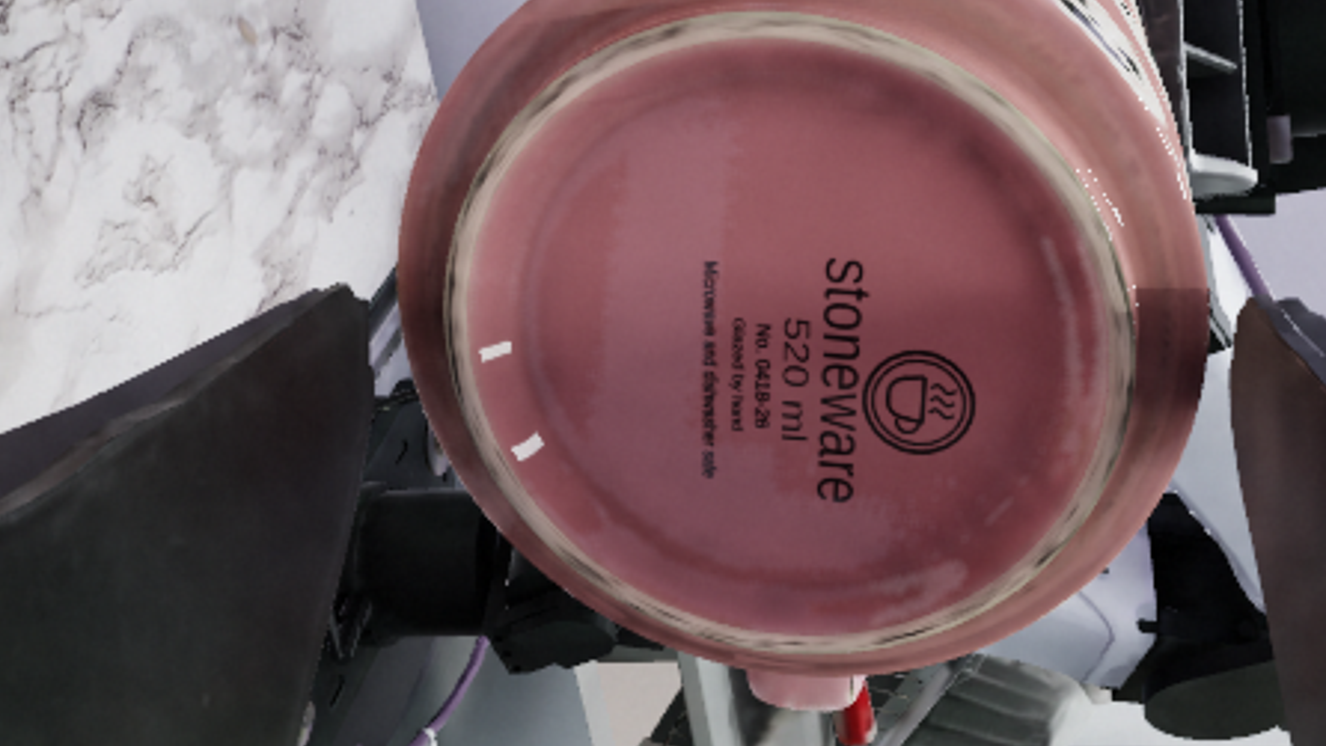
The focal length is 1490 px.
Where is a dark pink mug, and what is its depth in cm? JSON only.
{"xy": [774, 277], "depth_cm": 15.2}
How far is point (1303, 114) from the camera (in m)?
0.38
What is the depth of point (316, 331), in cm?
14.0
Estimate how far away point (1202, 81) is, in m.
0.29
